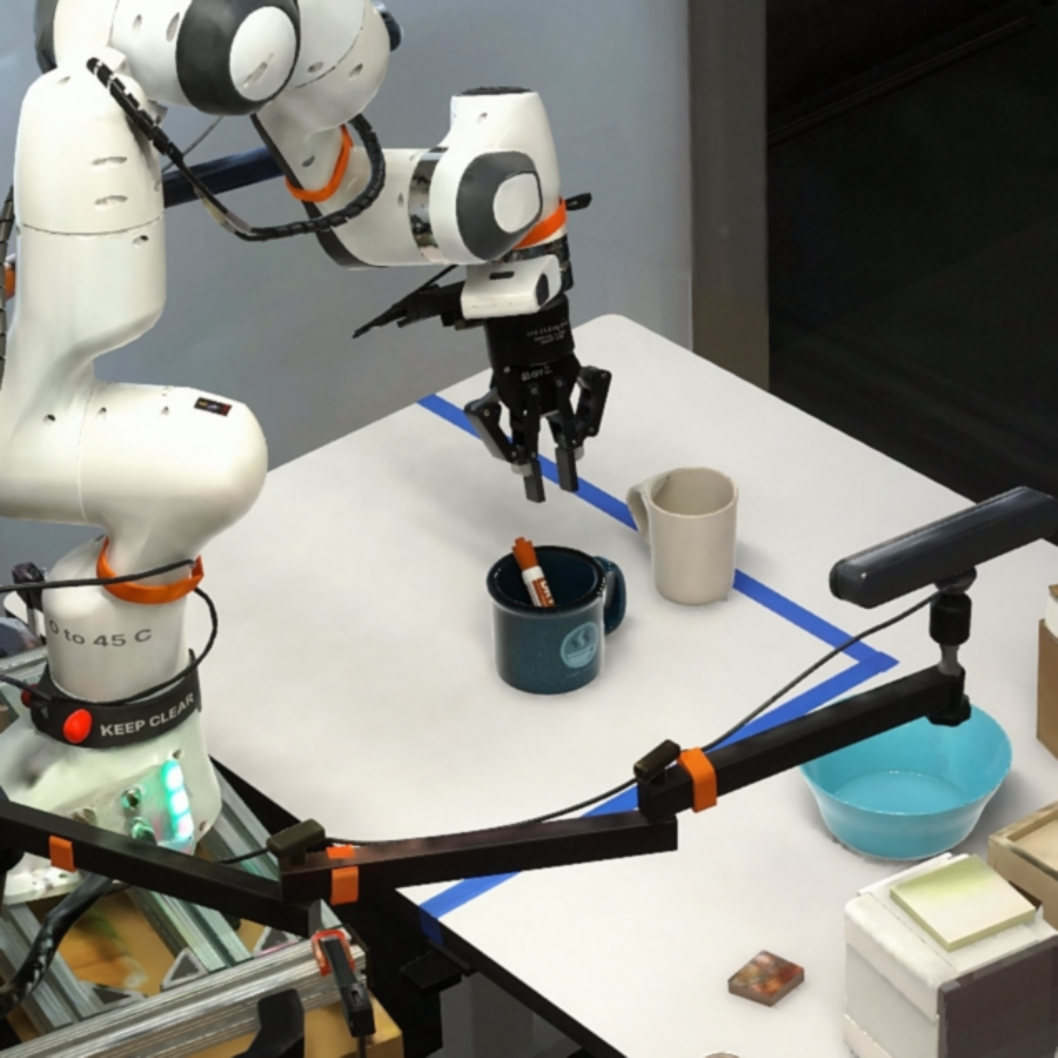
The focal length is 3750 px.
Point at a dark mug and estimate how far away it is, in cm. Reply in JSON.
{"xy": [562, 633], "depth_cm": 321.8}
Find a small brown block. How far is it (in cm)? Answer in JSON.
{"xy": [763, 976], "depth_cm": 291.0}
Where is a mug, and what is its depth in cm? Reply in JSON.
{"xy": [682, 531], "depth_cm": 330.8}
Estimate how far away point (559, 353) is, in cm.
317.6
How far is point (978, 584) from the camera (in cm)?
337.9
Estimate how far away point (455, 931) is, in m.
2.99
